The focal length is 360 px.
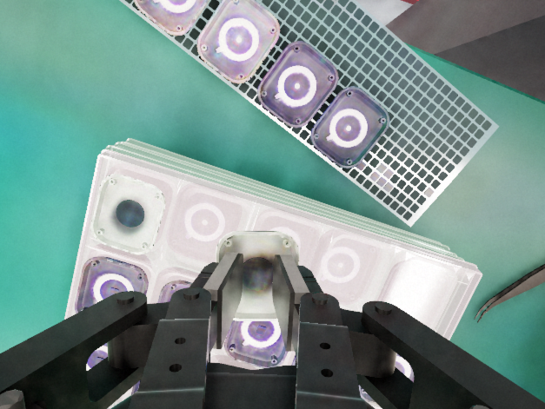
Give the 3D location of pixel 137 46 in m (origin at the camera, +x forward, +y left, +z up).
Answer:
(0.218, 0.081, 0.095)

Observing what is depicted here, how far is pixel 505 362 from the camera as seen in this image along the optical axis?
274 mm

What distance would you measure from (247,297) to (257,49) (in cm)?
14.3

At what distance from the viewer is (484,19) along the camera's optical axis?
1.206 feet

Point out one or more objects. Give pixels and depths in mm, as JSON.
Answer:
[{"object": "whitish rounded-square housing", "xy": [122, 208], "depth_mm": 199}, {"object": "rounded-square plastic housing", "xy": [240, 36], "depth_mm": 213}, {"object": "black tweezers", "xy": [522, 286], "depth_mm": 252}]

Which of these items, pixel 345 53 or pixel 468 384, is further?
pixel 345 53

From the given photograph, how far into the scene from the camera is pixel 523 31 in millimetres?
310

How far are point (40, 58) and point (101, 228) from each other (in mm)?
113

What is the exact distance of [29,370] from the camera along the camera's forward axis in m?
0.077

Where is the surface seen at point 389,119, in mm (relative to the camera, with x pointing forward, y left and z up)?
(227, -73, 53)

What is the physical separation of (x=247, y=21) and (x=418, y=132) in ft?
0.407

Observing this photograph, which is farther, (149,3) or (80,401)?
(149,3)

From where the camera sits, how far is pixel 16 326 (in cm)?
26.5

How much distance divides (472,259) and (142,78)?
24.9 centimetres

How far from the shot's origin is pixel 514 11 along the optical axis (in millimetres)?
319

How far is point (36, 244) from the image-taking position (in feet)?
0.817

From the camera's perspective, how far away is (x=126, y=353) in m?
0.105

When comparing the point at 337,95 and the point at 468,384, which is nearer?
the point at 468,384
